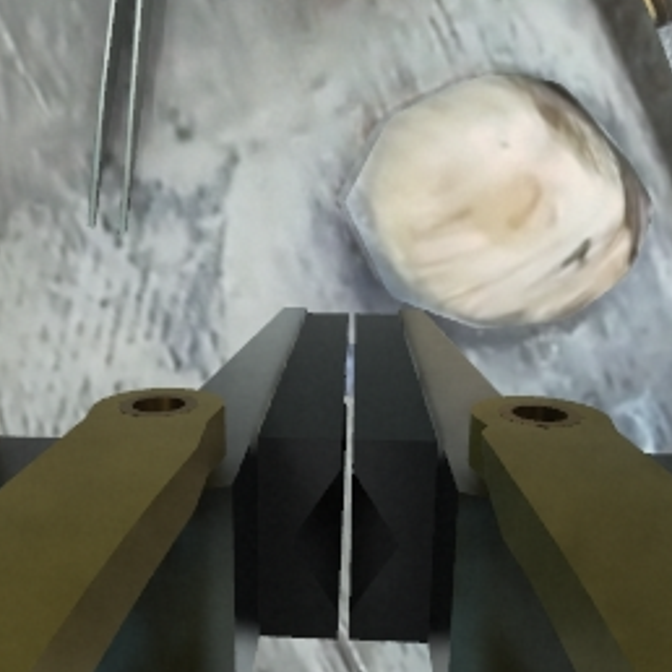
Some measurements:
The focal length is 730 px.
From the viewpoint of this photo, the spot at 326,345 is 10 cm away.
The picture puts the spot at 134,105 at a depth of 18 cm.
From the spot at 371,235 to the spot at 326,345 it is 7 cm.
